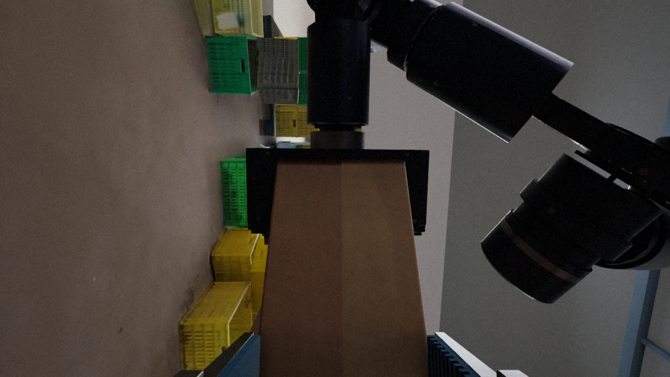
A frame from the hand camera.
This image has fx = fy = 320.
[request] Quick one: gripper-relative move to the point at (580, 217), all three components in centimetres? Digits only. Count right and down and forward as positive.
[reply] [+17.1, -6.0, +9.5]
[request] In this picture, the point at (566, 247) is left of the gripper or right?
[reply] right
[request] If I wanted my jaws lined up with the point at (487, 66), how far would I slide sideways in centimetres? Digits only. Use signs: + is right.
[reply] +11.2
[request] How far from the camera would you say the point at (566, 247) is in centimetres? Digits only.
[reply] 24.0
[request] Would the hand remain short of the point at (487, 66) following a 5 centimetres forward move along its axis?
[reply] yes
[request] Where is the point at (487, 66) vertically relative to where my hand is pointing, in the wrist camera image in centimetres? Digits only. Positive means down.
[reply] -17.3
